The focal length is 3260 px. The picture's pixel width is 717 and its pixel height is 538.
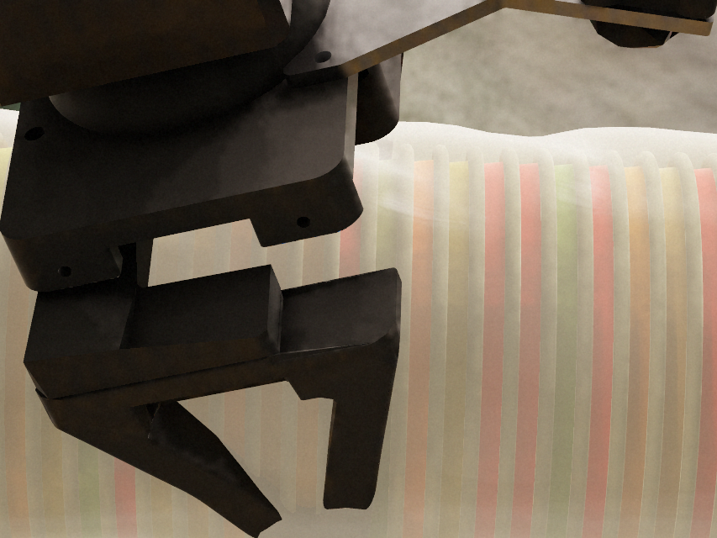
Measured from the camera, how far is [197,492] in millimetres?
624

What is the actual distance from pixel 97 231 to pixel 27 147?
0.032 m

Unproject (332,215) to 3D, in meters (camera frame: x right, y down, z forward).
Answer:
(-0.005, -0.009, 0.578)

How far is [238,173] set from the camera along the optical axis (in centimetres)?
58.0

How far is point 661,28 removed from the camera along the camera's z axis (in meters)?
0.596

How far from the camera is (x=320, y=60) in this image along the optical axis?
1.955 ft

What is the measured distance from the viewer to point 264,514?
2.071ft

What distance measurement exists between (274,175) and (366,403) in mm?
49

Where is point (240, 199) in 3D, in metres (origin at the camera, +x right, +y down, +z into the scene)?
(-0.021, -0.012, 0.576)

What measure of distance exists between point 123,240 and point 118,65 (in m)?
0.032

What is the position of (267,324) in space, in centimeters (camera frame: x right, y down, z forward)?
(-1.6, 1.0, 58.2)

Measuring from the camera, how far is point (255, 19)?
56.6 cm

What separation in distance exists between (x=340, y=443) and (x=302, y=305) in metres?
0.032

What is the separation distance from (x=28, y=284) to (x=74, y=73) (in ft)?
0.139

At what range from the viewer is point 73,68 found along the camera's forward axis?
575 mm

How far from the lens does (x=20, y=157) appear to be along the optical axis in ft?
1.977

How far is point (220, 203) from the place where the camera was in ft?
1.891
